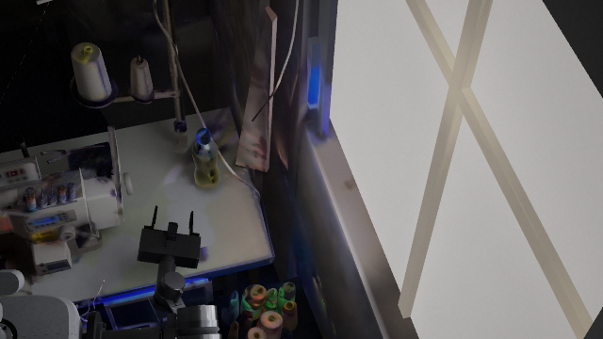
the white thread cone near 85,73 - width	9 cm.
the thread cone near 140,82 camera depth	274 cm.
